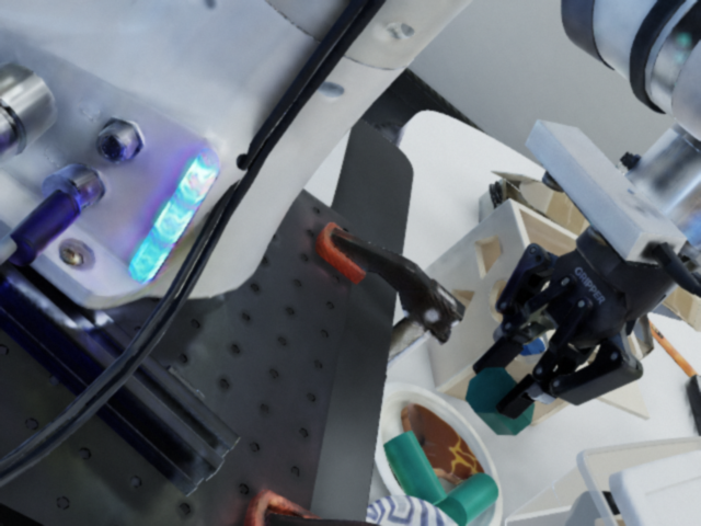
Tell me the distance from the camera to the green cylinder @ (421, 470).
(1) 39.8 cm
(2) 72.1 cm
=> 2
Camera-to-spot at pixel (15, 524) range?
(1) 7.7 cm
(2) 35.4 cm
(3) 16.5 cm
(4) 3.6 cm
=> 2
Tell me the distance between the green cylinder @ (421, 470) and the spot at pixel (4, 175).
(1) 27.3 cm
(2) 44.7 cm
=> 2
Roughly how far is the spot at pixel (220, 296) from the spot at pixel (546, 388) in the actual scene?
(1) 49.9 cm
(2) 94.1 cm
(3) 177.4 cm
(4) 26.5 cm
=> 4
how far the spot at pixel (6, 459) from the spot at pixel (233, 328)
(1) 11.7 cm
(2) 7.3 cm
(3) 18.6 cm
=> 3
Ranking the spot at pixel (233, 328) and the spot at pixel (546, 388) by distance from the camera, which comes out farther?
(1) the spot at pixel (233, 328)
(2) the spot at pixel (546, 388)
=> 2
